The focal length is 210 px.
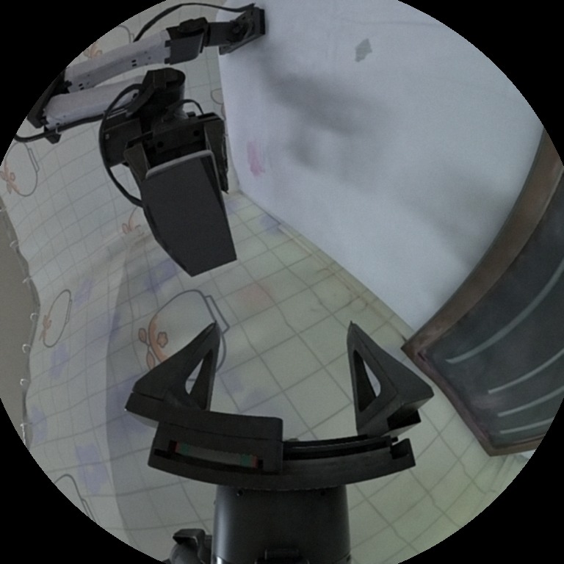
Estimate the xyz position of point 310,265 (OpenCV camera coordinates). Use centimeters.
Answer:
(5.7, -3.3, 42.0)

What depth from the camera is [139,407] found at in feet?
0.199

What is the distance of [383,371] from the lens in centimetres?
8.6

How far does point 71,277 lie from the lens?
1.531 ft

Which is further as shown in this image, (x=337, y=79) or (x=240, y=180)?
(x=240, y=180)

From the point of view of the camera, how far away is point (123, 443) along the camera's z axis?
20.5 cm

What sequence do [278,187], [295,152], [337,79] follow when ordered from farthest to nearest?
[278,187]
[295,152]
[337,79]

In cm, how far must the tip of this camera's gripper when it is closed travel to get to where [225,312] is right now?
23.9

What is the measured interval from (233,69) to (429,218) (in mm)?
545

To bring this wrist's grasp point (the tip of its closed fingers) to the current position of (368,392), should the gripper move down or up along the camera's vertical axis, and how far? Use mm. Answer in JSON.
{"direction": "down", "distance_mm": 38}

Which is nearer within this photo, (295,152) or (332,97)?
(332,97)

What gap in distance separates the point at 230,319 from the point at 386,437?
0.310 meters

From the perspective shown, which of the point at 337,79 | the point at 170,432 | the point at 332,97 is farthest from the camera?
the point at 332,97

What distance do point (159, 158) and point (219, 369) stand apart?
29.8cm

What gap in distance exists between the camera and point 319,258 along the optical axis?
0.431 m

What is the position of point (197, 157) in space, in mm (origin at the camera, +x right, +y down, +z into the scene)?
(-60, -88, 122)

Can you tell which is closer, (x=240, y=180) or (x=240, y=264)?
(x=240, y=264)

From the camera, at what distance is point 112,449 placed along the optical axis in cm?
19.3

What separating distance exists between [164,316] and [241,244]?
23.7 centimetres

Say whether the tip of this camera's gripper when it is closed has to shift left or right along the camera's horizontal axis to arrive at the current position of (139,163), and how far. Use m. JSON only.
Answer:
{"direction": "left", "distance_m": 0.119}

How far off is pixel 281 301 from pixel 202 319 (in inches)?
5.73

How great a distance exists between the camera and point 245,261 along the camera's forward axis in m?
0.449

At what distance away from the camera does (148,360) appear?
312 mm

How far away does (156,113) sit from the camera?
18.8cm

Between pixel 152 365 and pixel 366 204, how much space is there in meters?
0.435

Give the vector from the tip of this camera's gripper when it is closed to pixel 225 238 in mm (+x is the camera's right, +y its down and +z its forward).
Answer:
(-51, -73, 38)

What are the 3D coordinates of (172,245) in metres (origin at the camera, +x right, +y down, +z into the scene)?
(-0.092, -0.031, 0.159)
